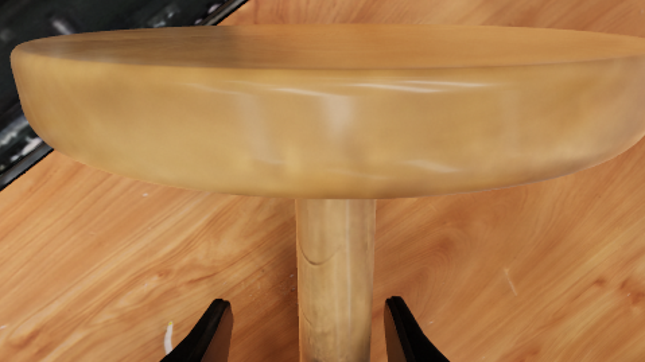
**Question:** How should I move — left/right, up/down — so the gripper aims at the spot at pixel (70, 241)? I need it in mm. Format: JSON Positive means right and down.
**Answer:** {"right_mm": -110, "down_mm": -20}

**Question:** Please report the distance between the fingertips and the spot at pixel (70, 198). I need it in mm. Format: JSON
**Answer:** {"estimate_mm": 120}

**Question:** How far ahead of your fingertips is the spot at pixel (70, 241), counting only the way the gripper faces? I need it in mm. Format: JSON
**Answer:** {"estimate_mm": 36}

